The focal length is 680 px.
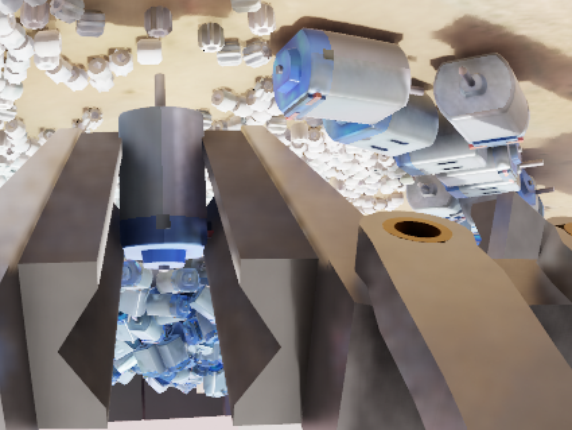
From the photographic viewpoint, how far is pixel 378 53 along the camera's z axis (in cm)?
13.9

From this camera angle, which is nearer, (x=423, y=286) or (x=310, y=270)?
(x=423, y=286)

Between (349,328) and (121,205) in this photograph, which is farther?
(121,205)

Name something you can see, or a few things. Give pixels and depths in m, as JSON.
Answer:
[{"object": "motor", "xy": [152, 192], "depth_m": 0.108}]

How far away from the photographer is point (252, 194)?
83mm

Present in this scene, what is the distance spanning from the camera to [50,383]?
64 mm

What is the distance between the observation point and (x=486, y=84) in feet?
0.488

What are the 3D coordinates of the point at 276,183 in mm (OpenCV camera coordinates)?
(-1, -4, 87)

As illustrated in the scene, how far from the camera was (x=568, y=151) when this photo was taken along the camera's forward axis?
0.759 feet

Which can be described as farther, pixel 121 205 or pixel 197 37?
pixel 197 37

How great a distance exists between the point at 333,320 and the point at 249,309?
0.022 metres

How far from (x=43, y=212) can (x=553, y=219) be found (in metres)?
0.055

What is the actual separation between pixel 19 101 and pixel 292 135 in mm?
78

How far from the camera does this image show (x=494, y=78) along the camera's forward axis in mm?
148

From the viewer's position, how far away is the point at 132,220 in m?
0.108

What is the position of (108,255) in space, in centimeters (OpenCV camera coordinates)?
(-2.6, 0.6, 9.8)

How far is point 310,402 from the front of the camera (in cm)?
6.7
